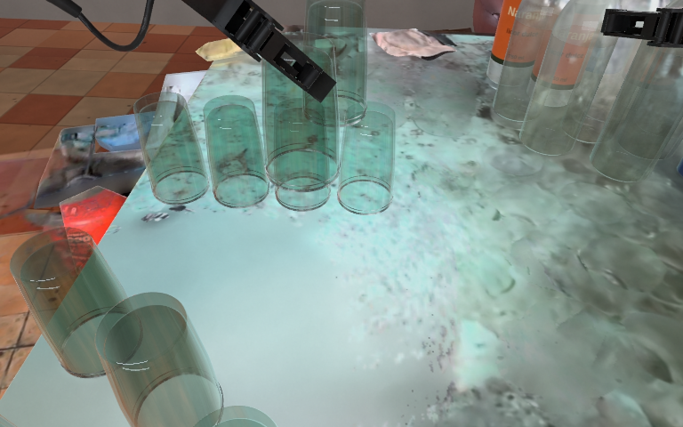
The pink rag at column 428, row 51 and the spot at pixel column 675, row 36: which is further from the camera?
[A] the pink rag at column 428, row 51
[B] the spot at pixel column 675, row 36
[A]
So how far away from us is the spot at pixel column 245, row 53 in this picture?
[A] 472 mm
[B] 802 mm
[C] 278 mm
[B]
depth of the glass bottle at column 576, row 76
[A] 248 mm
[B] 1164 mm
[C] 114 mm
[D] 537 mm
[D]
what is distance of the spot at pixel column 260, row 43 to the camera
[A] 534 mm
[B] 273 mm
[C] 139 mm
[B]
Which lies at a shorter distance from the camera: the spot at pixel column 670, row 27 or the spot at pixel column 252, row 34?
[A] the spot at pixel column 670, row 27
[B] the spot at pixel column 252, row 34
[B]
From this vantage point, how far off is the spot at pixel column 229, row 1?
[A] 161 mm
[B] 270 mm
[B]
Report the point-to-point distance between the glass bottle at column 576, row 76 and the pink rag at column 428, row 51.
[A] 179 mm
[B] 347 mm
[B]
